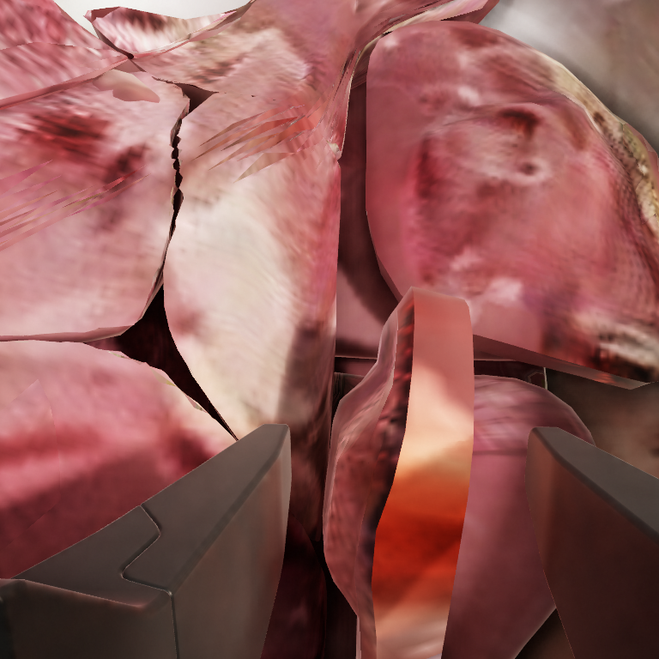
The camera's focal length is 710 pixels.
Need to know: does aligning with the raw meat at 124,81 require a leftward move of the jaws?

yep

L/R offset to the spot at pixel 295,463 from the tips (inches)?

left by 0.8 in

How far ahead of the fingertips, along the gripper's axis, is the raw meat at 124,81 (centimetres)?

6.4 cm

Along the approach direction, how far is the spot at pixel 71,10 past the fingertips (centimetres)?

16.5 cm

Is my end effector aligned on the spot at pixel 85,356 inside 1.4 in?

nope

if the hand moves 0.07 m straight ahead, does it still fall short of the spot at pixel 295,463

nope

